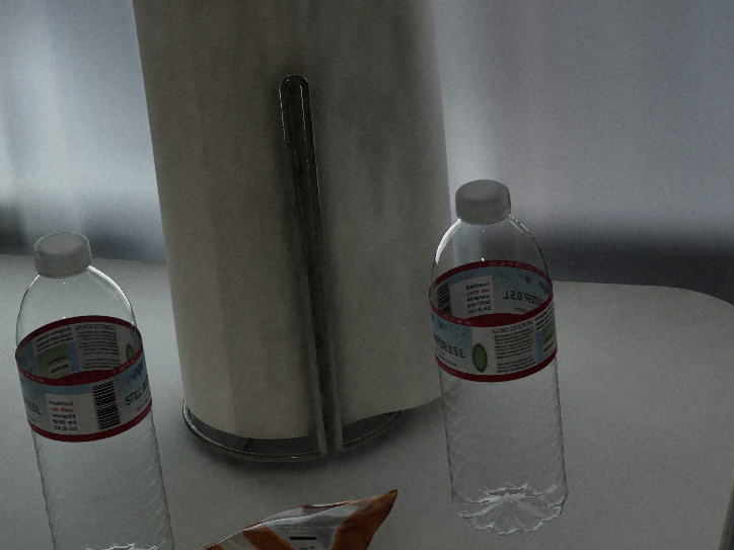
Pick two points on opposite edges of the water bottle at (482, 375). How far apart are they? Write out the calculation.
True span ≈ 6.2 cm
Endpoints: (440, 380), (557, 369)
Apparent span = √((557 − 440)² + (380 − 369)²) = 118 px
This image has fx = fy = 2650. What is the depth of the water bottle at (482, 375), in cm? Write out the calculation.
Depth = focal length × true span ÷ apparent span = 2650 × 6.2 ÷ 118 = 139.2 cm
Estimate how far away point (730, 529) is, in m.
1.431
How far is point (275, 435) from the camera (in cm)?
149.0
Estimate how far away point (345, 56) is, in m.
1.397
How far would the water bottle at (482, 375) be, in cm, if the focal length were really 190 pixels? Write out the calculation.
Depth = focal length × true span ÷ apparent span = 190 × 6.2 ÷ 118 = 10.0 cm
